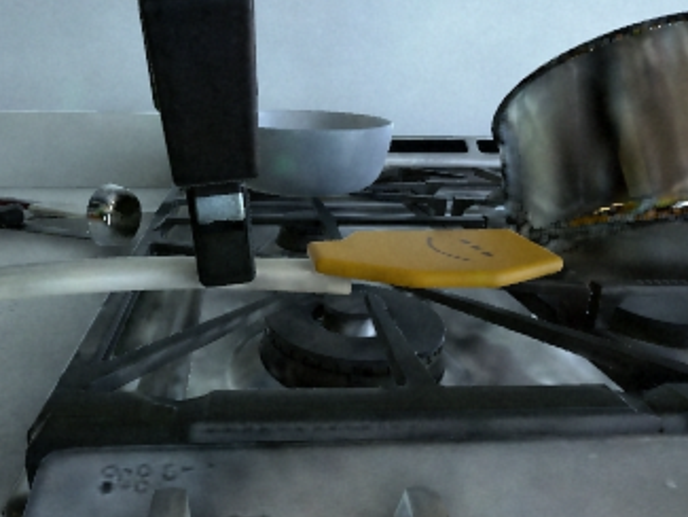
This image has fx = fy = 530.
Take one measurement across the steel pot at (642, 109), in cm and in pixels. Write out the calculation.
Physical span ≈ 14.8 cm
Edge pixels: (632, 23), (686, 279)
Span in pixels = √((686 − 632)² + (279 − 23)²) = 262 px
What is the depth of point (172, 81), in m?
0.135
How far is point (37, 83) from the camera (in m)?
0.710
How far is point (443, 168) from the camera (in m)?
0.681
